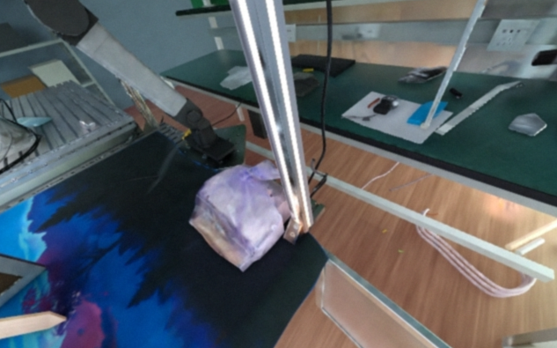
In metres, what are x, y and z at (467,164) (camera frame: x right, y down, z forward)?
(0.455, -0.023, 0.473)

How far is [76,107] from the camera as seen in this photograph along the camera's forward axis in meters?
0.936

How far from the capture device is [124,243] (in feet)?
1.426

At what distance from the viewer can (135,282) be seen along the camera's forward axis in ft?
1.213

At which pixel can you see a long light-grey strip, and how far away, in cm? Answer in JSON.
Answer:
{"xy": [456, 120], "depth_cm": 59.1}

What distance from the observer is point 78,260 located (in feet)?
1.381

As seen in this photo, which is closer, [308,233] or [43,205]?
[308,233]

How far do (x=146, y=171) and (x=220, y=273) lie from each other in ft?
1.454

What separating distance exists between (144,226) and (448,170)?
751mm

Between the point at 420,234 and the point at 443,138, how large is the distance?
0.769m

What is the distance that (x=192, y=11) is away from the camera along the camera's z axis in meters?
1.296

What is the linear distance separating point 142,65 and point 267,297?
0.513 meters

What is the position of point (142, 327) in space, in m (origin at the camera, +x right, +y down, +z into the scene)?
(-0.223, 0.250, 0.317)

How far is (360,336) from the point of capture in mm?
637

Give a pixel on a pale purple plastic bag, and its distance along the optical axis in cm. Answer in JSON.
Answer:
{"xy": [236, 202], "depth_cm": 41.4}

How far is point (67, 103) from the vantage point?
3.271 ft

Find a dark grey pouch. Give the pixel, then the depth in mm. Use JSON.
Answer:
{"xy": [301, 78], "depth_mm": 912}

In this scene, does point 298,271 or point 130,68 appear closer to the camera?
point 298,271

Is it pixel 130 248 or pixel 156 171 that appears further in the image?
pixel 156 171

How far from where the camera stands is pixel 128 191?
556 mm
